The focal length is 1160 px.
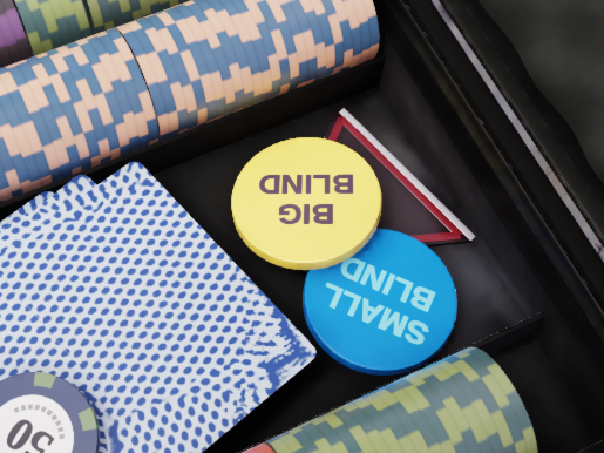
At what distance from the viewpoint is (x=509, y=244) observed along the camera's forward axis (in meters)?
0.364

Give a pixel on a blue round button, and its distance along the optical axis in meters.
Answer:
(411, 286), 0.372 meters

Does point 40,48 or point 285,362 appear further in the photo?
point 40,48

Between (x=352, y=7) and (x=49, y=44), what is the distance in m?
0.100

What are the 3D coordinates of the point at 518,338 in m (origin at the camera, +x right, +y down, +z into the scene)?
(0.068, 0.035, 0.368)

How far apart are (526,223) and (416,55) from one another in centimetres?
6.9

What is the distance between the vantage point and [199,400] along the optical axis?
0.337 m

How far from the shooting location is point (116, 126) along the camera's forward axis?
36.2cm

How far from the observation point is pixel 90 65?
0.359m

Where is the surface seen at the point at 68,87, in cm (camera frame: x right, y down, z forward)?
(-7.2, -4.3, 35.5)

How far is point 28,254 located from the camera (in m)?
0.352

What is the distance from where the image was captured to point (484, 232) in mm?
378

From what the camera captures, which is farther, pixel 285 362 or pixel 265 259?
pixel 265 259

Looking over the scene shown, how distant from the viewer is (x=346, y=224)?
0.373 m

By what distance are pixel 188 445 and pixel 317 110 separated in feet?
0.434

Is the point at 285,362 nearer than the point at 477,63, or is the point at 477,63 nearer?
the point at 285,362

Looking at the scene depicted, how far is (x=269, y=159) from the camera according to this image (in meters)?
0.388

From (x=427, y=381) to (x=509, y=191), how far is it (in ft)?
0.236

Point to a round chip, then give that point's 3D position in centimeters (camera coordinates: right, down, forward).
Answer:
(33, 432), at (-7.6, 5.8, 32.5)
